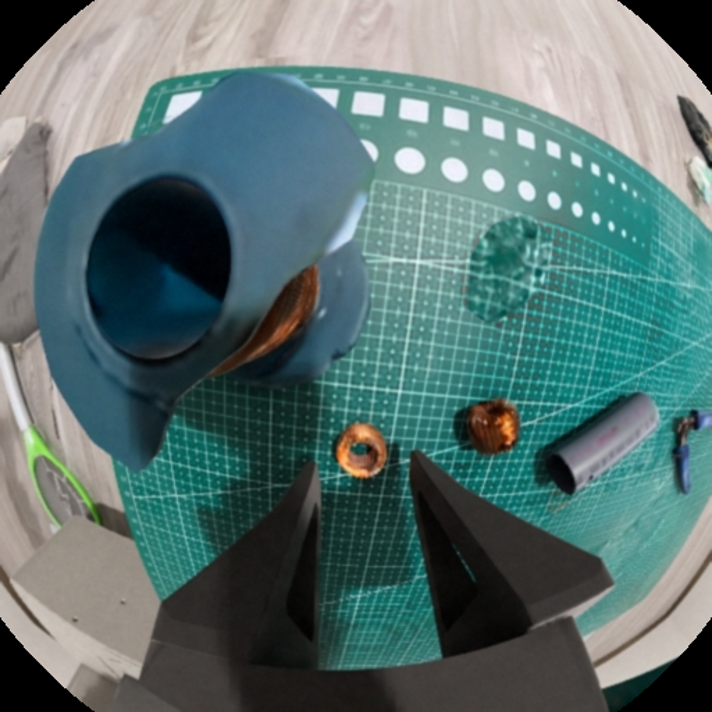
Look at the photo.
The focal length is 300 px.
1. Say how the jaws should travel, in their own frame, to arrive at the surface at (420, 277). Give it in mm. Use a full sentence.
For the jaws to reach the surface at (420, 277), they need to travel 23mm to the right, 63mm up and 31mm forward.
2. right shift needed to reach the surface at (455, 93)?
Yes
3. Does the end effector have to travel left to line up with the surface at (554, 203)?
No
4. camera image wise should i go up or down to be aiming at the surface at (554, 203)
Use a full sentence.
To point straight at the surface at (554, 203), the robot's hand shifts in its camera picture up.
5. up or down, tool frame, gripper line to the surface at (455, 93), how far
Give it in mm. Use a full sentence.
In the end effector frame, the vertical misalignment between the approach axis and the surface at (455, 93) is 147mm up.
